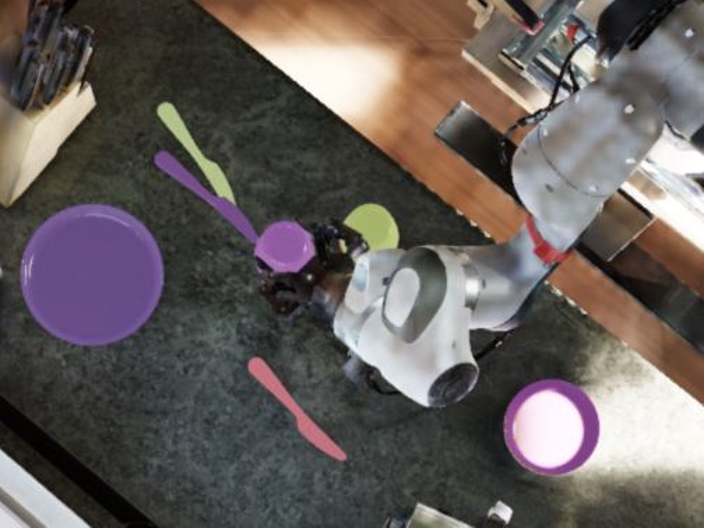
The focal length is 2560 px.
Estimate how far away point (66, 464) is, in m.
2.062
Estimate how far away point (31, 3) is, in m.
3.121
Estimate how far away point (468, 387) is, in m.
2.936
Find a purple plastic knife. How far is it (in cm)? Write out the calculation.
Position in the image: (218, 203)
Opposite edges: (156, 153), (255, 233)
Size in pixels = sqrt((255 - 156)^2 + (233 - 153)^2) = 127 px
Real size ≈ 16.6 cm
Depth = focal length * real size / size in pixels = 2560 * 16.6 / 127 = 334.6 cm
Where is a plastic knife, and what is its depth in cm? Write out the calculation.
Position in the image: (217, 179)
Opposite edges: (161, 104), (235, 204)
Size in pixels = sqrt((235 - 161)^2 + (204 - 104)^2) = 124 px
Real size ≈ 16.4 cm
Depth = focal length * real size / size in pixels = 2560 * 16.4 / 124 = 338.6 cm
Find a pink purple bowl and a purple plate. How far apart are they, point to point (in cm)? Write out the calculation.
Pink purple bowl: at (558, 411), depth ≈ 325.2 cm
Purple plate: at (64, 266), depth ≈ 333.1 cm
Difference in the image plane ≈ 65.6 cm
Depth difference = 333.1 - 325.2 = 7.9 cm
Total distance = sqrt(difference in the image plane^2 + depth difference^2) = sqrt(65.6^2 + 7.9^2) = 66.1 cm
